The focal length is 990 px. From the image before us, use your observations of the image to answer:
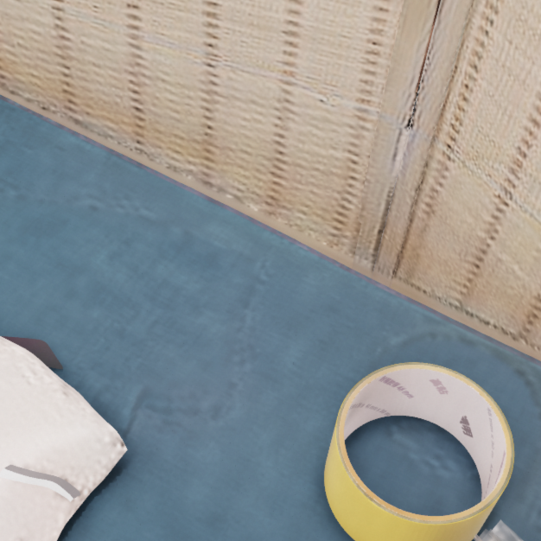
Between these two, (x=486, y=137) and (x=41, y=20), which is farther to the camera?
(x=41, y=20)

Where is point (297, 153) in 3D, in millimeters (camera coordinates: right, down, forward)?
(24, -103, 873)

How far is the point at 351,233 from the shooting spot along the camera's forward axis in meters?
0.932

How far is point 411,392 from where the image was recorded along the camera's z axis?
51.3cm

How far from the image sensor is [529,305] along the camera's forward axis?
77.8cm

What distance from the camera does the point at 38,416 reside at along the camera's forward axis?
48.4 centimetres

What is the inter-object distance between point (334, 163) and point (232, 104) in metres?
0.103

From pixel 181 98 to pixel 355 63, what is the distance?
0.164m

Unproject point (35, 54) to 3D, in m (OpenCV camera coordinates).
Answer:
(-0.204, -0.187, 0.865)

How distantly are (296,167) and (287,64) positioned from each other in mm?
113

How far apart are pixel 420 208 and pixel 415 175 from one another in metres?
0.034

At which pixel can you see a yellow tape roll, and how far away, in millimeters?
[435,394], 510 millimeters

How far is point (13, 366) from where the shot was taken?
0.500m

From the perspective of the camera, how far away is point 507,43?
681mm

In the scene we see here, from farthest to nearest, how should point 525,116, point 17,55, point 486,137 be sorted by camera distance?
1. point 17,55
2. point 486,137
3. point 525,116

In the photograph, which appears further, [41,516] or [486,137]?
[486,137]

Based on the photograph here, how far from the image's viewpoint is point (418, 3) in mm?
722

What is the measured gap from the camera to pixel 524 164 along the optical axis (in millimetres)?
718
